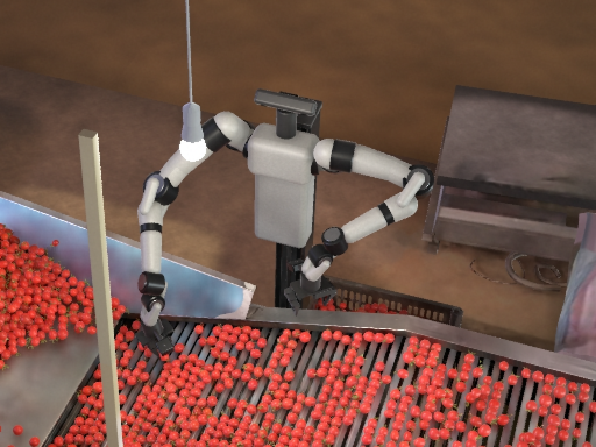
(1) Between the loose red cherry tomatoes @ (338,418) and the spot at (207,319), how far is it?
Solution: 0.6 m.
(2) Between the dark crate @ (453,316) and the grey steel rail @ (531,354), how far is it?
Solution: 0.6 m.
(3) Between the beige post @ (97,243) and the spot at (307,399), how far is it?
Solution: 1.0 m.
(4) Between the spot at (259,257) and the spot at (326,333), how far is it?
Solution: 1.4 m.
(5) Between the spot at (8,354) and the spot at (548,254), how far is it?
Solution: 2.2 m.
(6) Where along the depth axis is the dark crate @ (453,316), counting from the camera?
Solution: 3.7 m.
